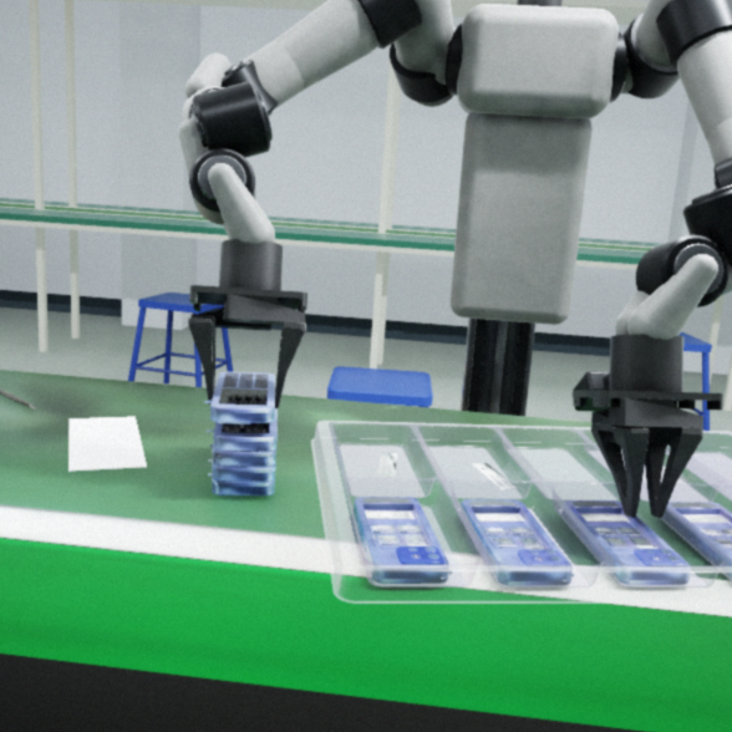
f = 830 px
Do you think the blue phone @ <235, 406> or the white label sheet @ <121, 442> is closer to the camera?
blue phone
Relative to the camera, is the surface at <141, 644> nearer than the surface at <223, 580>? Return a boolean.
true
distance from camera to the surface at <152, 519> in m?
0.660
What's the distance from my viewpoint to the surface at <701, 9> in m?
0.959
